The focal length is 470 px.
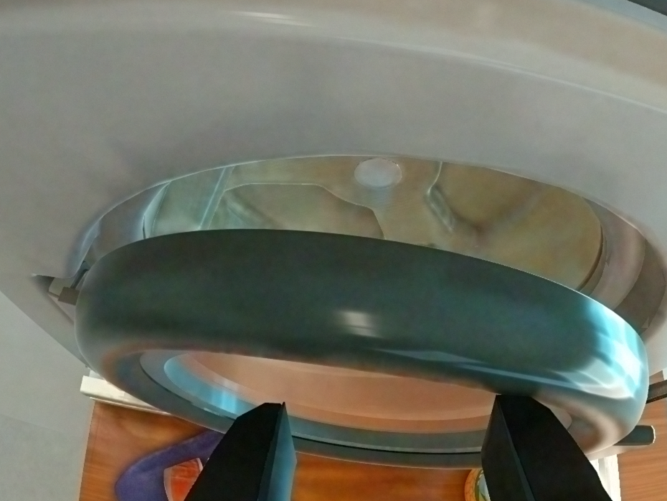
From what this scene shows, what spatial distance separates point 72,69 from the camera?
8.1 centimetres

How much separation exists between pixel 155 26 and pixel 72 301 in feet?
0.462

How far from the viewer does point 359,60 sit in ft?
0.255

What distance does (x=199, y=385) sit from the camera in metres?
0.232

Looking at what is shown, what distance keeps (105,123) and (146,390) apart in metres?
0.157

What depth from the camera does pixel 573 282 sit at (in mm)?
240

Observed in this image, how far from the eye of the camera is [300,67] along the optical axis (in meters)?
0.080

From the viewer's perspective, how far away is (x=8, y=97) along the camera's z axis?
0.287ft

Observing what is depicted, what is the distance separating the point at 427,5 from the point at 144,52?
5.3cm

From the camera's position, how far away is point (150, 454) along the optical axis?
0.366 metres

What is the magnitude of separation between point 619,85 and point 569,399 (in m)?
0.077

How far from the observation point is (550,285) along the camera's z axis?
103 mm

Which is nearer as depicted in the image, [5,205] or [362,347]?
[362,347]

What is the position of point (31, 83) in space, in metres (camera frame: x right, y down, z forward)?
(-0.067, -0.035, 0.084)

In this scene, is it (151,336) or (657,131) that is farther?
(151,336)

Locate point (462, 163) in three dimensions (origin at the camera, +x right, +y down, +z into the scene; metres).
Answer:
(0.028, -0.019, 0.099)

